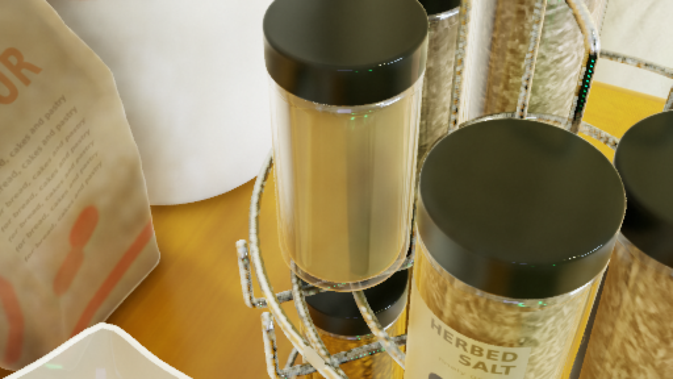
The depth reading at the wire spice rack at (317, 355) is 9 inches.
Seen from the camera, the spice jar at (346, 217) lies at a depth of 10 inches.
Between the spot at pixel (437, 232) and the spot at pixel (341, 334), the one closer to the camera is the spot at pixel (437, 232).
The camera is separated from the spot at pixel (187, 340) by 18 inches.
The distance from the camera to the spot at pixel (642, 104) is 23 inches.
